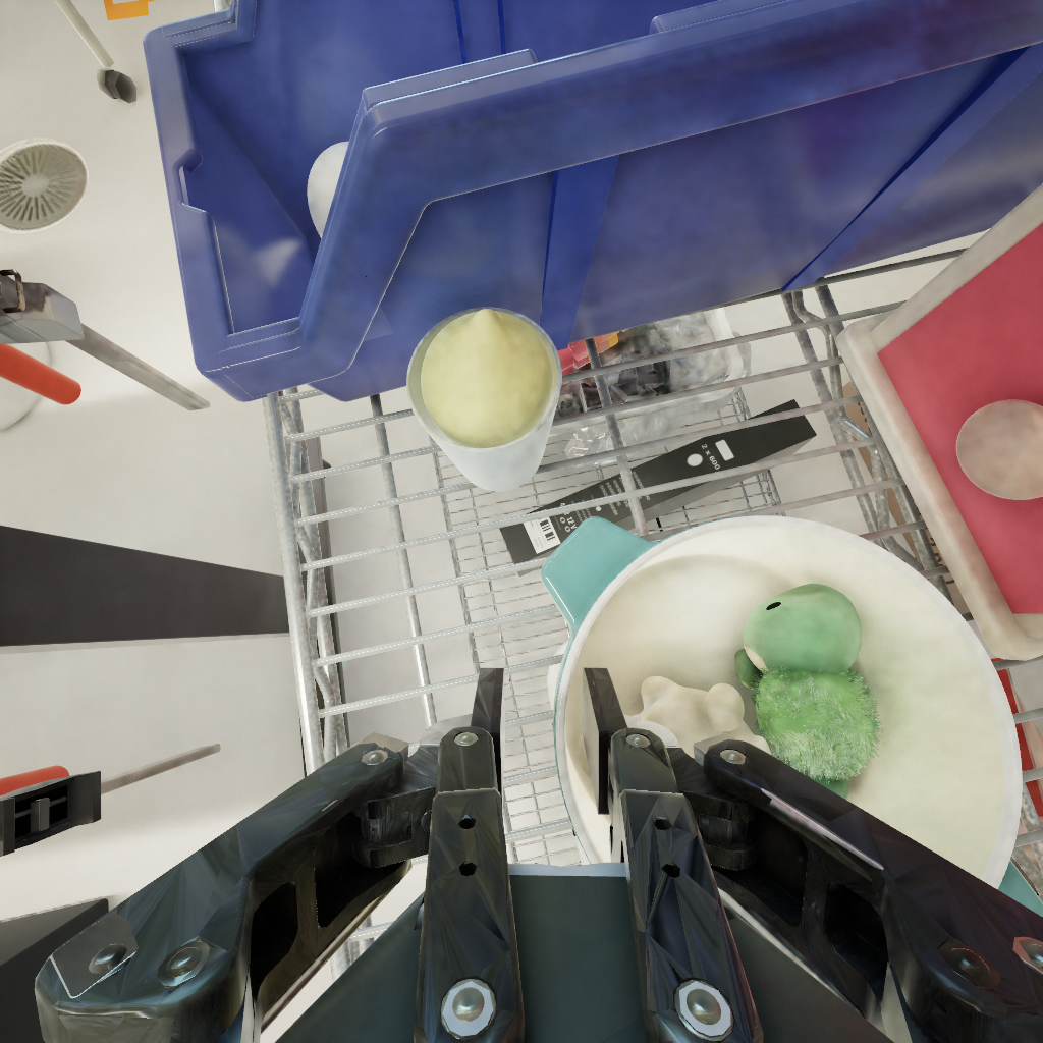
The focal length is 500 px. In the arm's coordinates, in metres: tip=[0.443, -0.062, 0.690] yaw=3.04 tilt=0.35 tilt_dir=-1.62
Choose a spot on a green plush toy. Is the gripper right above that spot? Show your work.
Green plush toy: at (834, 707)
Going straight down, the gripper lands at: (532, 639)
Offset right in the image: about 0.097 m
Offset up in the image: about -0.004 m
Image right, in the arm's axes = (cos(yaw), sin(yaw)) = (cos(3.04), sin(3.04)) = (-0.995, 0.101)
Image up, in the arm's axes = (-sin(yaw), cos(yaw)) = (-0.101, -0.995)
Move = offset right * image right + offset up * image up = 0.097 * (-0.995, 0.101) + (-0.004) * (-0.101, -0.995) = (-0.096, 0.014) m
New position = tip + move = (0.443, -0.062) + (-0.096, 0.014) = (0.347, -0.048) m
Distance to move = sqrt((-0.096)^2 + 0.014^2) = 0.097 m
Lined up (within 0.02 m)? 0.097 >= 0.02, so no
